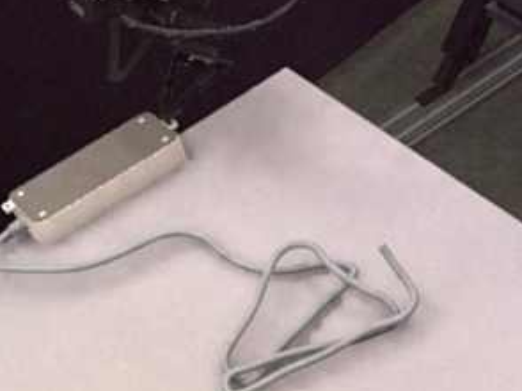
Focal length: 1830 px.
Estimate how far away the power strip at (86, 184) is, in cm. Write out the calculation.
True span: about 18.4 cm
Opposite edges: (11, 230), (175, 131)
Apparent span = sqrt((175 - 11)^2 + (230 - 131)^2) = 192 px
Depth = focal length * true span / apparent span = 1830 * 18.4 / 192 = 175.4 cm
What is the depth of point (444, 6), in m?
2.96
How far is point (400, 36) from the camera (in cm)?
294.0
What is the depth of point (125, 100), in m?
2.66
